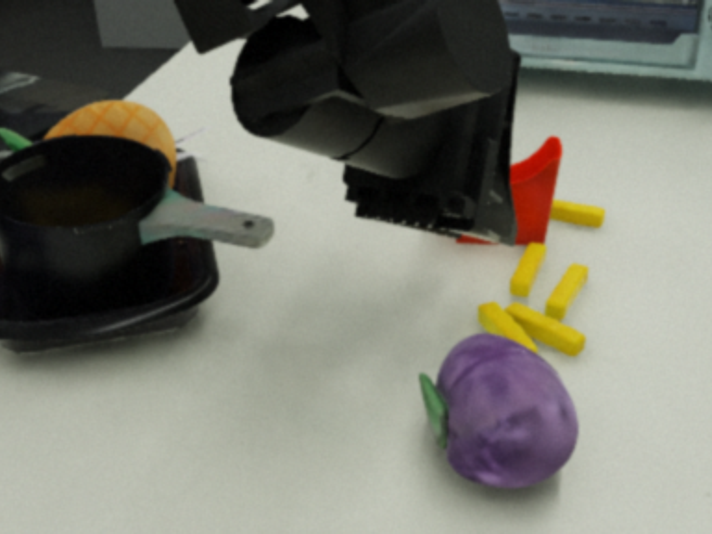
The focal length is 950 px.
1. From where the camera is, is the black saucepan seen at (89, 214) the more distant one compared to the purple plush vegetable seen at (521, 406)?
yes
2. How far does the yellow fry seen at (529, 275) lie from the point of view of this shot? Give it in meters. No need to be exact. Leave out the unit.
0.60
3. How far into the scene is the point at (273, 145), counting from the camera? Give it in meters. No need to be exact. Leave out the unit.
0.81
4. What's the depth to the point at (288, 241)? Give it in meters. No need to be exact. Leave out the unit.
0.67
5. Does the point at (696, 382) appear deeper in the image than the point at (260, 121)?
yes
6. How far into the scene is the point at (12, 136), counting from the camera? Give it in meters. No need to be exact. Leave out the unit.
0.67
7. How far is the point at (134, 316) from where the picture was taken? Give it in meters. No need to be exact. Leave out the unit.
0.55
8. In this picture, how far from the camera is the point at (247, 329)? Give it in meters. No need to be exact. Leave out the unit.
0.58
